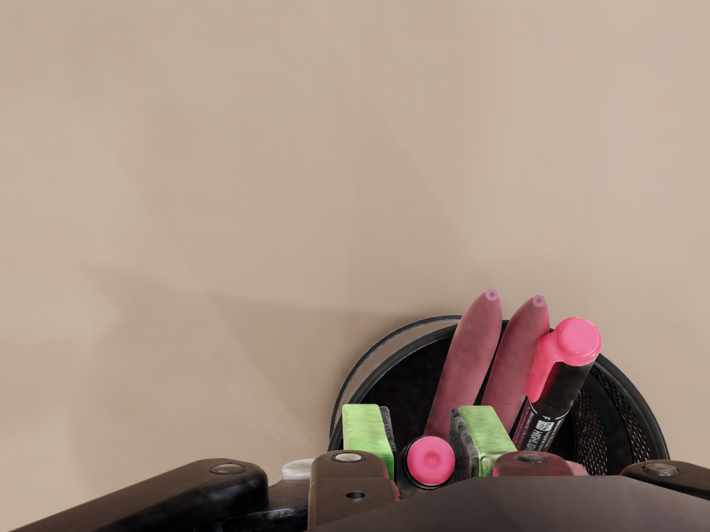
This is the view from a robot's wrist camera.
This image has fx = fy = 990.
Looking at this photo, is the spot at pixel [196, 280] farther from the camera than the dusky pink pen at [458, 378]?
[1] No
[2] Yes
[2]
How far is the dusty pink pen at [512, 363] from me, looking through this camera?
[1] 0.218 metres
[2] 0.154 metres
[1]
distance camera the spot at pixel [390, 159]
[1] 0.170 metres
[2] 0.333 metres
[2]
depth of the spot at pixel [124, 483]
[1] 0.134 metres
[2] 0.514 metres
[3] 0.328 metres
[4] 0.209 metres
[3]
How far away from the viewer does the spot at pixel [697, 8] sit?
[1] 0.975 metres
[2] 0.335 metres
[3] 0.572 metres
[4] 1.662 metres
[2]
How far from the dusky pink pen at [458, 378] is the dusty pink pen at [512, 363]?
0.016 metres
